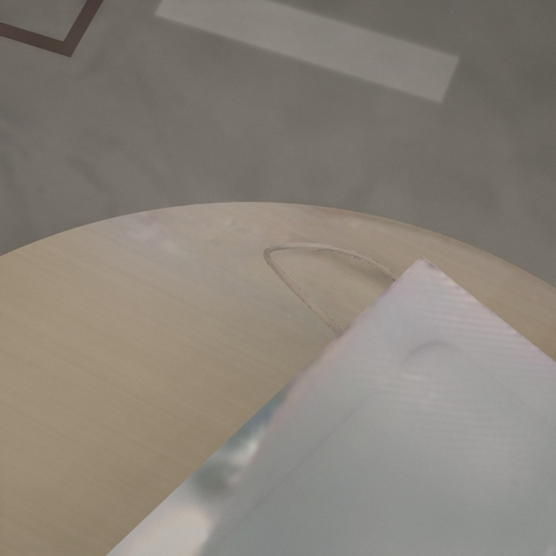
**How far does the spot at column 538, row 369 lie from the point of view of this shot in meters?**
1.023 metres

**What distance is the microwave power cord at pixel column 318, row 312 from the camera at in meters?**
1.143 metres

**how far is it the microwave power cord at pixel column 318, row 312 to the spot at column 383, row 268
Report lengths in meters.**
0.172 metres

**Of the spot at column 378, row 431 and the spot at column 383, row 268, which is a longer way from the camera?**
The spot at column 383, row 268

